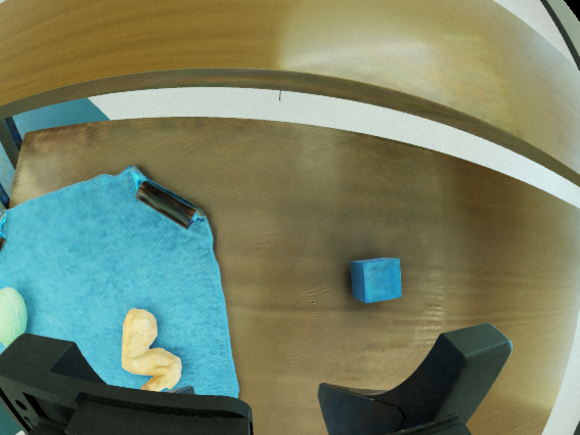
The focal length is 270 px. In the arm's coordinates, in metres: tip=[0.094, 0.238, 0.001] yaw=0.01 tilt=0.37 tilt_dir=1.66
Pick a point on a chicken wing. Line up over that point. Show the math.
Chicken wing: at (135, 351)
Where the gripper would land: (257, 356)
Gap right in the image ≈ -0.096 m
Gap up in the image ≈ 0.007 m
Image right, in the arm's axes = (cos(yaw), sin(yaw)) = (cos(0.01), sin(0.01)) = (1.000, 0.010)
Image up, in the arm's axes = (-sin(yaw), cos(yaw)) = (-0.010, 1.000)
Move = gap right * image right + gap up * image up = -0.096 * (1.000, 0.010) + 0.007 * (-0.010, 1.000) = (-0.096, 0.006) m
New position = tip + move = (0.094, 0.238) + (-0.096, 0.006) = (-0.002, 0.244) m
Length of the move = sqrt((-0.096)^2 + 0.006^2) = 0.096 m
Lined up before moving (within 0.02 m)? 0.096 >= 0.02, so no
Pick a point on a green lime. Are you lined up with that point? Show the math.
Green lime: at (9, 310)
Where the gripper would land: (257, 356)
Gap right in the image ≈ -0.229 m
Gap up in the image ≈ 0.031 m
Image right, in the arm's axes = (cos(yaw), sin(yaw)) = (cos(0.01), sin(0.01)) = (1.000, 0.010)
Image up, in the arm's axes = (-sin(yaw), cos(yaw)) = (-0.010, 1.000)
Move = gap right * image right + gap up * image up = -0.229 * (1.000, 0.010) + 0.031 * (-0.010, 1.000) = (-0.229, 0.029) m
New position = tip + move = (0.094, 0.238) + (-0.229, 0.029) = (-0.135, 0.267) m
Length of the move = sqrt((-0.229)^2 + 0.029^2) = 0.231 m
Lined up (within 0.02 m)? 0.231 >= 0.02, so no
